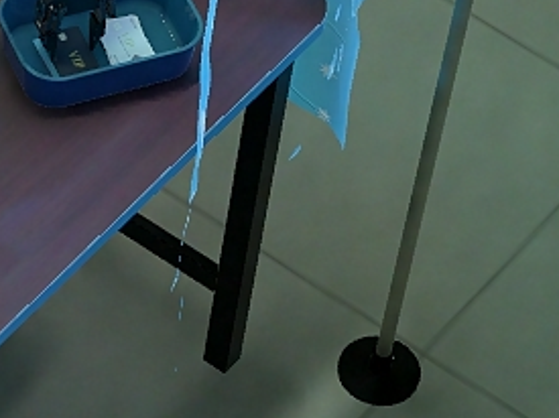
Depth reading at the blue storage box seen at (173,9)? Answer: approximately 4.53 meters
Compute the depth of pixel (82,256) in camera coordinates. Answer: approximately 4.32 meters
What's the range from the camera to pixel (360,378)? Answer: approximately 5.16 meters
Any idea how far pixel (68,414) is from the blue storage box seen at (173,9)? Answer: approximately 0.78 meters
Of the two, pixel (547,339) and pixel (220,96), which is closest to the camera? Answer: pixel (220,96)
Pixel (521,244) — depth? Answer: approximately 5.37 meters
